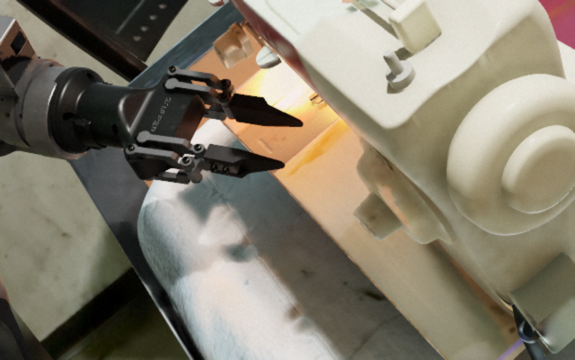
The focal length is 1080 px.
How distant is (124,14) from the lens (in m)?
1.312

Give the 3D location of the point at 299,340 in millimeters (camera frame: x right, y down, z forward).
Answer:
(9, 117, 792)

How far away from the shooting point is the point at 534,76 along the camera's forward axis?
0.530 metres

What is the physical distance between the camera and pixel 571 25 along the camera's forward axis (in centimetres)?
90.3

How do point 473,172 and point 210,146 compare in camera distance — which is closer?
point 473,172

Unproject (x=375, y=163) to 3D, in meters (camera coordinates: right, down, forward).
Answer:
(0.049, -0.009, 0.605)

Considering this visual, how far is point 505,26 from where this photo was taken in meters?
0.522

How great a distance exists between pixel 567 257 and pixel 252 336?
0.914 feet

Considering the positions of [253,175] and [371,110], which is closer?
[371,110]

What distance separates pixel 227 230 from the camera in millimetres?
901

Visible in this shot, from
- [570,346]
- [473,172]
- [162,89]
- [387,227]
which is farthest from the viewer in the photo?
[162,89]

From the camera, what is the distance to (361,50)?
0.557m

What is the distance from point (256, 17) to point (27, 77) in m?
0.297

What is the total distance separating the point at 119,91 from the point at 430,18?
0.372 meters

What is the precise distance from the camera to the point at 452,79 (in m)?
0.519

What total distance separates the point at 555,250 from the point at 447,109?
0.145m

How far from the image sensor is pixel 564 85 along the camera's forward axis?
52.8 cm

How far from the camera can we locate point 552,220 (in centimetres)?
61.0

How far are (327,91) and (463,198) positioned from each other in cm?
9.6

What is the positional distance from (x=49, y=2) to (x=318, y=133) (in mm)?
498

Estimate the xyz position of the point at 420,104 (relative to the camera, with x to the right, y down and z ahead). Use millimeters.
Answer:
(64, -36, 519)

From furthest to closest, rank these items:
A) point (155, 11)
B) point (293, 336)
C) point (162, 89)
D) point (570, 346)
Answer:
point (155, 11) → point (162, 89) → point (293, 336) → point (570, 346)

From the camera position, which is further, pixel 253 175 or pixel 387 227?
pixel 253 175
